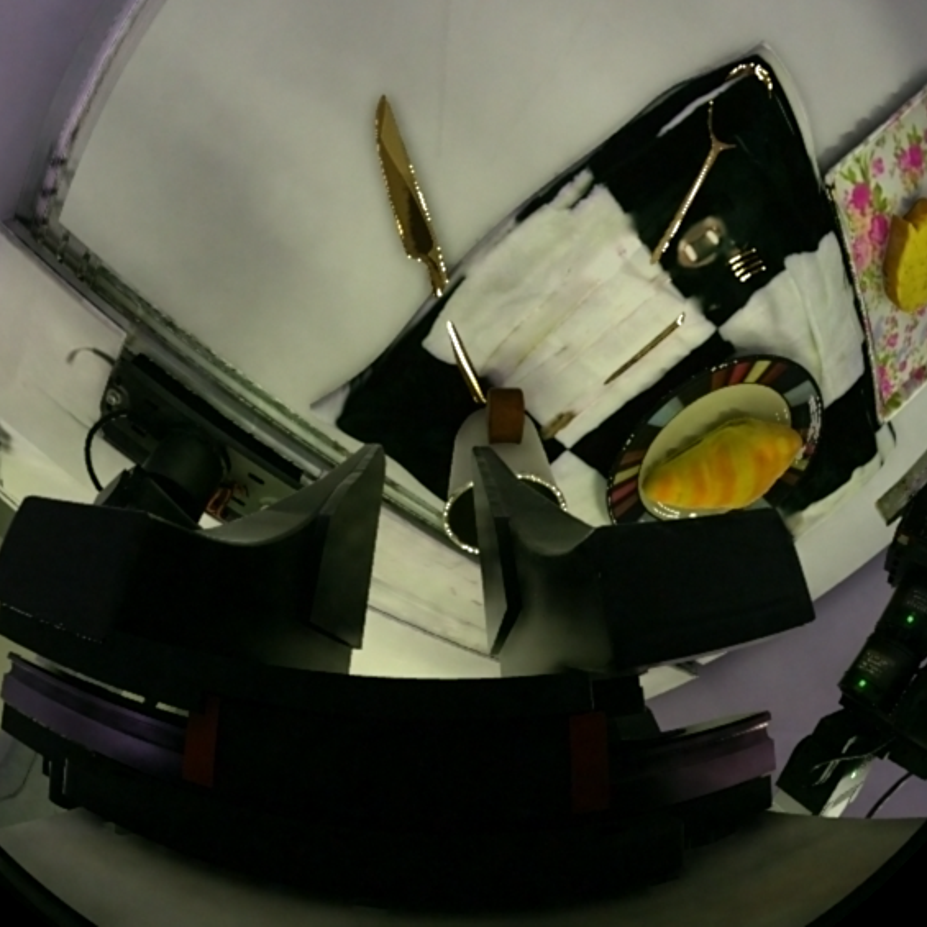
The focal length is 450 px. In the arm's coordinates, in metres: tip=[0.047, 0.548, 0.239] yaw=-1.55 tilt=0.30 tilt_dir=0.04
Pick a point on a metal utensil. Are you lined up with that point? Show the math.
Metal utensil: pixel (684, 204)
Going straight down, the gripper lands at: (440, 280)
Error right in the picture ≈ 0.156 m
Error up in the picture ≈ 0.059 m
Picture right, in the arm's axes = (cos(yaw), sin(yaw)) = (cos(-1.55), sin(-1.55)) = (0.021, -1.000)
Picture up, in the arm's axes = (-sin(yaw), cos(yaw)) = (1.000, 0.021)
Move = error right · picture right + error up · picture up = 0.156 · (0.021, -1.000) + 0.059 · (1.000, 0.021) = (0.062, -0.155) m
New position = tip + move = (0.047, 0.548) + (0.062, -0.155) = (0.109, 0.393) m
Distance to move = √(0.062² + (-0.155)²) = 0.167 m
Lined up (within 0.02 m)? 0.167 ≥ 0.02, so no
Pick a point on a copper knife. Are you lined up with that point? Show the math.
Copper knife: pixel (407, 187)
Going straight down, the gripper lands at: (440, 280)
Error right in the picture ≈ -0.018 m
Error up in the picture ≈ 0.059 m
Picture right, in the arm's axes = (cos(yaw), sin(yaw)) = (cos(-1.55), sin(-1.55)) = (0.021, -1.000)
Picture up, in the arm's axes = (-sin(yaw), cos(yaw)) = (1.000, 0.021)
Move = error right · picture right + error up · picture up = -0.018 · (0.021, -1.000) + 0.059 · (1.000, 0.021) = (0.059, 0.019) m
New position = tip + move = (0.047, 0.548) + (0.059, 0.019) = (0.106, 0.567) m
Distance to move = √(0.059² + 0.019²) = 0.062 m
Lined up (within 0.02 m)? 0.062 ≥ 0.02, so no
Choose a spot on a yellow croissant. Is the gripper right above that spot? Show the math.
Yellow croissant: pixel (726, 479)
Going straight down, the gripper lands at: (440, 280)
Error right in the picture ≈ 0.224 m
Error up in the picture ≈ -0.137 m
Picture right, in the arm's axes = (cos(yaw), sin(yaw)) = (cos(-1.55), sin(-1.55)) = (0.021, -1.000)
Picture up, in the arm's axes = (-sin(yaw), cos(yaw)) = (1.000, 0.021)
Move = error right · picture right + error up · picture up = 0.224 · (0.021, -1.000) + (-0.137) · (1.000, 0.021) = (-0.132, -0.227) m
New position = tip + move = (0.047, 0.548) + (-0.132, -0.227) = (-0.085, 0.321) m
Distance to move = √((-0.132)² + (-0.227)²) = 0.263 m
Lined up (within 0.02 m)? 0.263 ≥ 0.02, so no
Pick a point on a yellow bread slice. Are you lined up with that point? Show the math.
Yellow bread slice: pixel (926, 274)
Going straight down, the gripper lands at: (440, 280)
Error right in the picture ≈ 0.424 m
Error up in the picture ≈ 0.052 m
Picture right, in the arm's axes = (cos(yaw), sin(yaw)) = (cos(-1.55), sin(-1.55)) = (0.021, -1.000)
Picture up, in the arm's axes = (-sin(yaw), cos(yaw)) = (1.000, 0.021)
Move = error right · picture right + error up · picture up = 0.424 · (0.021, -1.000) + 0.052 · (1.000, 0.021) = (0.061, -0.423) m
New position = tip + move = (0.047, 0.548) + (0.061, -0.423) = (0.108, 0.125) m
Distance to move = √(0.061² + (-0.423)²) = 0.427 m
Lined up (within 0.02 m)? 0.427 ≥ 0.02, so no
